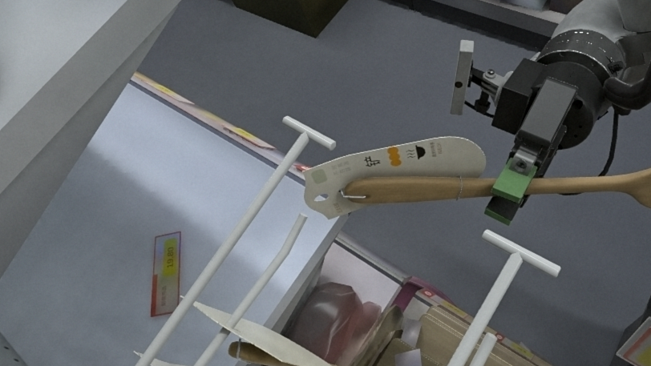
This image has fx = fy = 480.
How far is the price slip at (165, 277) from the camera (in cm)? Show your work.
Real size ≈ 10.0 cm
Edges: (164, 314), (167, 233)
Apparent size = √((167 - 164)² + (314 - 233)²) = 81 px
Depth = focal length · real size / apparent size = 480 · 10.0 / 81 = 59.3 cm
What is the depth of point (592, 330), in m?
1.279
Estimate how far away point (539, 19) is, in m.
1.606
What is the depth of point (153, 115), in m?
0.704
